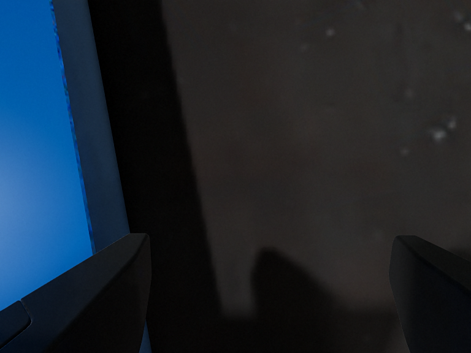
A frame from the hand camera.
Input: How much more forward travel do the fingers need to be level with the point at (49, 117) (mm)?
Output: 18 millimeters
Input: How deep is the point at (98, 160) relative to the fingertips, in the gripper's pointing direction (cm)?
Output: 3.0 centimeters
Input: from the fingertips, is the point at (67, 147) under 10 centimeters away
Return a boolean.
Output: true
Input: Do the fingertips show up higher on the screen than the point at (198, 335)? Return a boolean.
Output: true
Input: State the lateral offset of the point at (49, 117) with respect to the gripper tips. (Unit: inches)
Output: 1.9 inches left
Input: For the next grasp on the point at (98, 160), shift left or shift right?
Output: left
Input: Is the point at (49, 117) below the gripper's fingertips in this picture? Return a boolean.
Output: false
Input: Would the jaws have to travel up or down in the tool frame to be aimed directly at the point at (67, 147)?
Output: up
